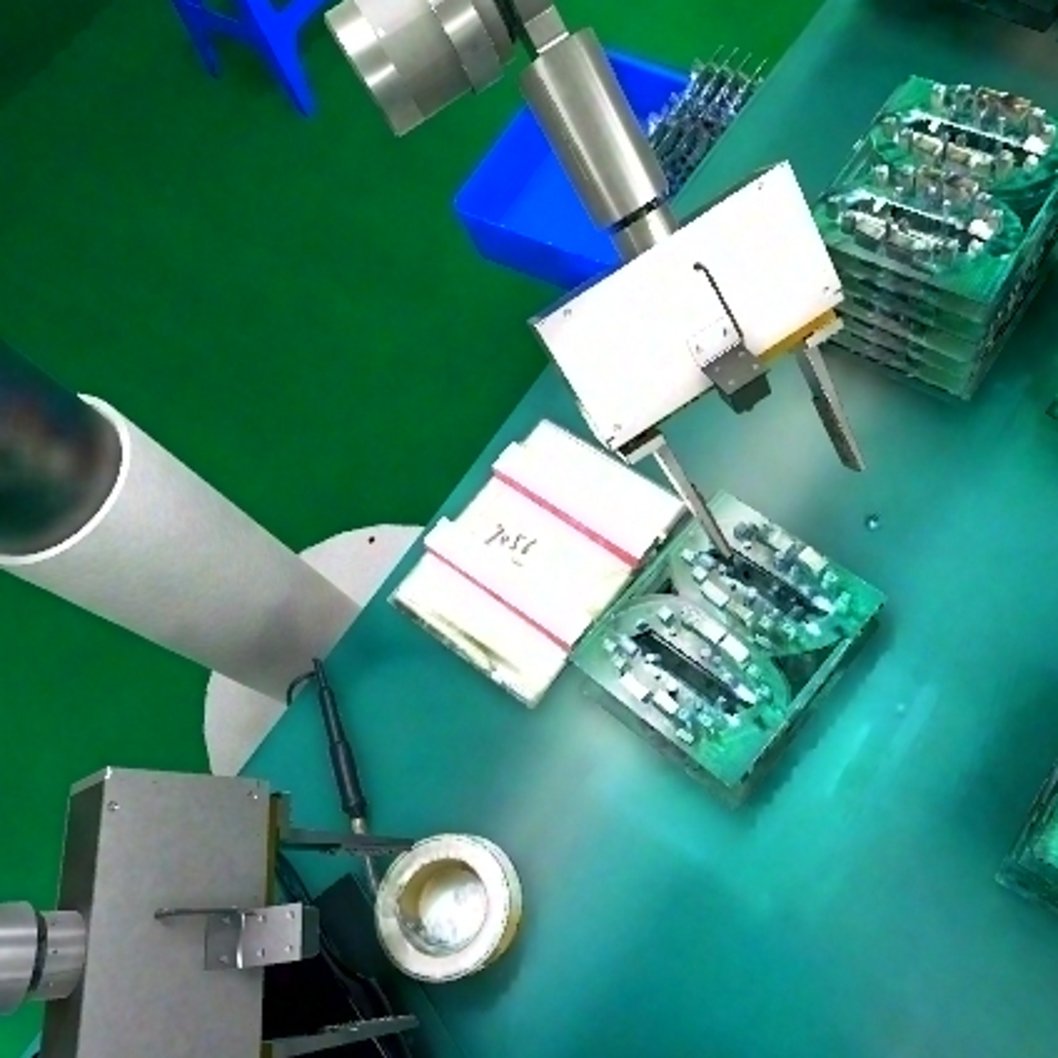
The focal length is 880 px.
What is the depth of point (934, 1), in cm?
86.6
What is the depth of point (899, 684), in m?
0.640
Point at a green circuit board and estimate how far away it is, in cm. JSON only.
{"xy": [734, 652], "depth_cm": 61.0}
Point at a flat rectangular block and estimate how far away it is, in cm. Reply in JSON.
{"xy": [522, 600], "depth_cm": 69.2}
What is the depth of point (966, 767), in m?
0.613
